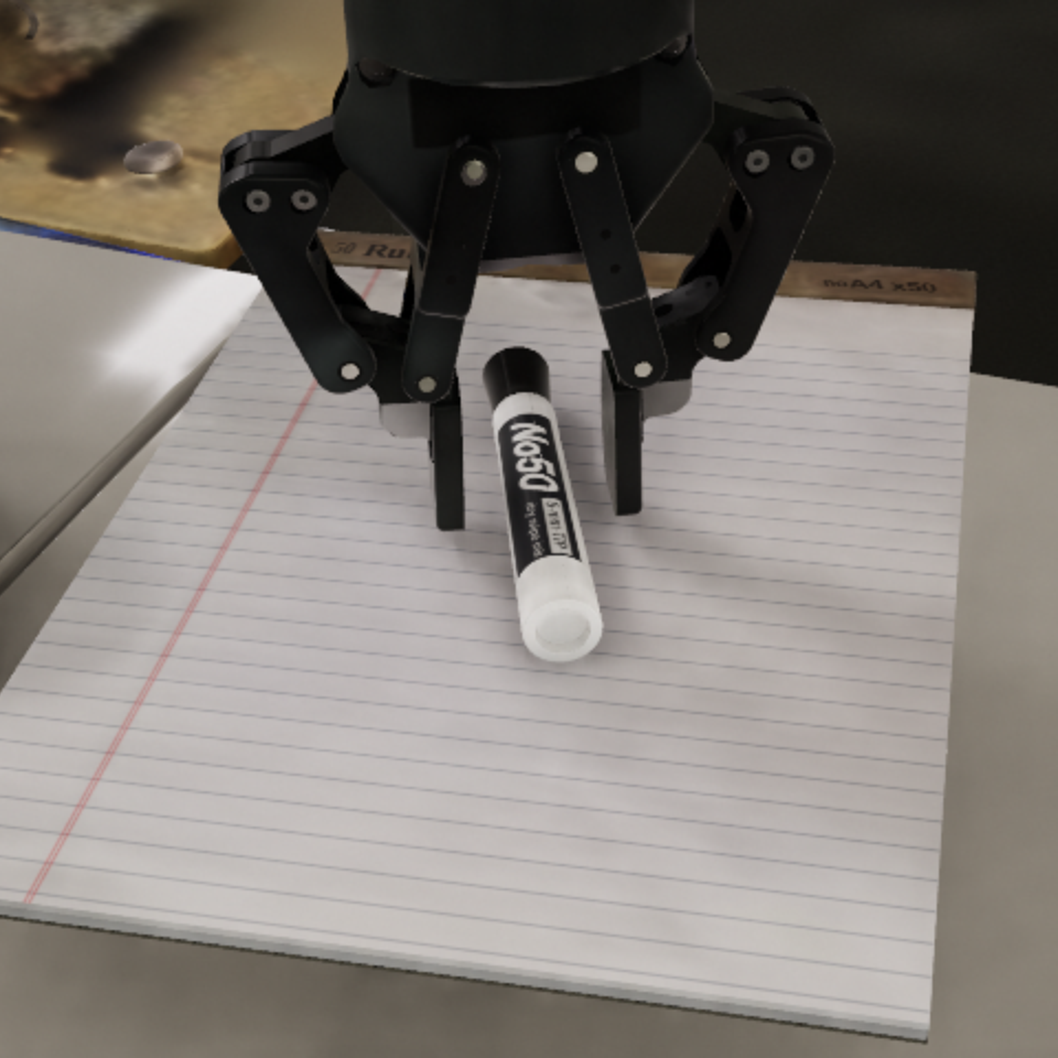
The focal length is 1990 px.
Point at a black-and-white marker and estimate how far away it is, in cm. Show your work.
Location: (560, 554)
Endpoints: (509, 532), (579, 521)
Apparent span = sqrt((579 - 509)**2 + (532 - 521)**2) = 71 px
Physical span ~ 1.7 cm
Depth = focal length * physical span / apparent span = 1990 * 1.7 / 71 = 47.6 cm
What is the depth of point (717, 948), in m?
0.388
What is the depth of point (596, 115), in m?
0.436
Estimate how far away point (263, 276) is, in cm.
44.7
